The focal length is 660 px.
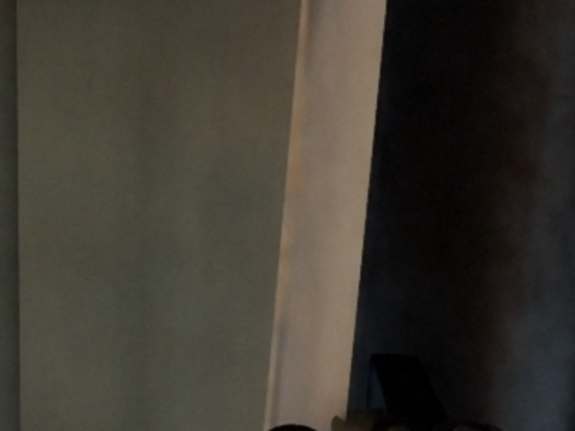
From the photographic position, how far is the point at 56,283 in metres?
1.092

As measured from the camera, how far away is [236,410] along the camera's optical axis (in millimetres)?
1009

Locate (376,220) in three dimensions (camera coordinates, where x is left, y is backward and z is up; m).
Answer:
(-0.027, -0.205, -0.002)

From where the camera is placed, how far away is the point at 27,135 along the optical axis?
1.101 m

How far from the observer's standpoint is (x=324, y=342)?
139 millimetres

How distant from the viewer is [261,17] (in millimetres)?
993

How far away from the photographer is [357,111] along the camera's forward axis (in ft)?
0.440

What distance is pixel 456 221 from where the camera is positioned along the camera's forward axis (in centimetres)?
17.3

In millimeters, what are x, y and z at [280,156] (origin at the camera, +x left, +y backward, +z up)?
(12, -987, 82)

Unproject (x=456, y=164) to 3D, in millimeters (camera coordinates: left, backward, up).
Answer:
(-44, -175, 12)

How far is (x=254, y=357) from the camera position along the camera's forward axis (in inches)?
39.37

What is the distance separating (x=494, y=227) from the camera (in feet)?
0.535
